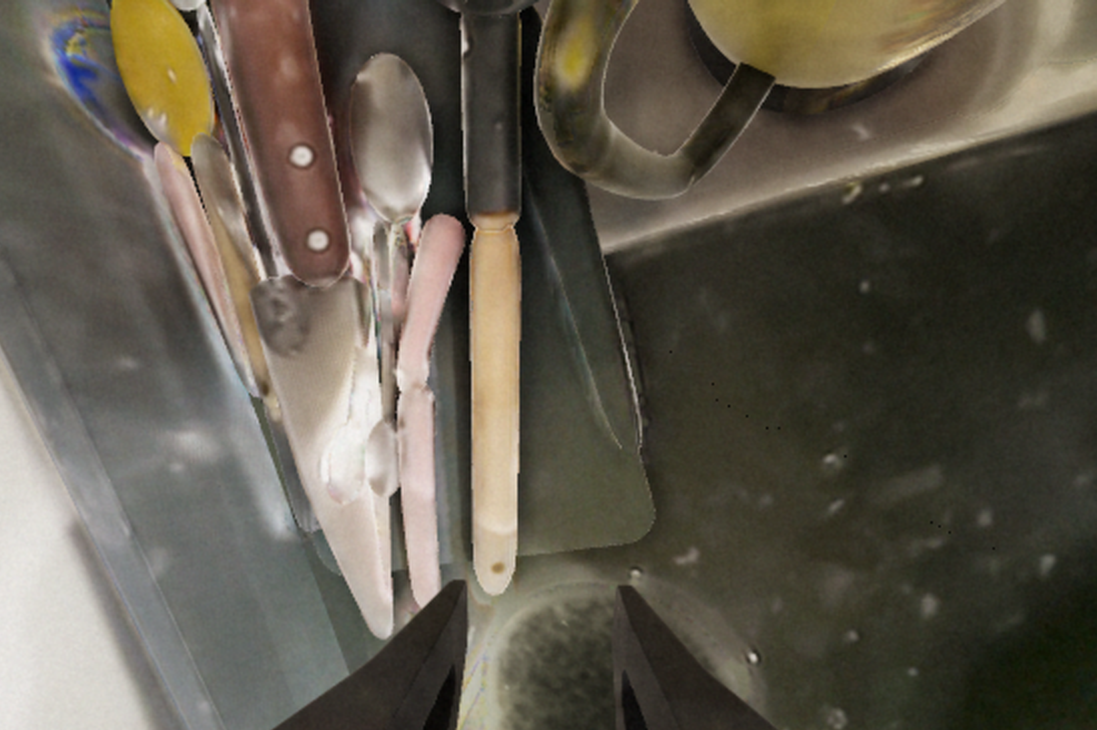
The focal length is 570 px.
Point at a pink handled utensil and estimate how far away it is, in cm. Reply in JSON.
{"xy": [426, 582], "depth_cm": 25.1}
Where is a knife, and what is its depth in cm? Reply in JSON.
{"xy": [313, 333], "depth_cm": 22.1}
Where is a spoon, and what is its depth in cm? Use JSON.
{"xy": [398, 133], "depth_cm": 21.0}
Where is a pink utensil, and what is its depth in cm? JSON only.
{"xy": [167, 161], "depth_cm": 23.3}
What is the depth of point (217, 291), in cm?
24.2
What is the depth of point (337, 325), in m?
0.221
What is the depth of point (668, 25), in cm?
27.7
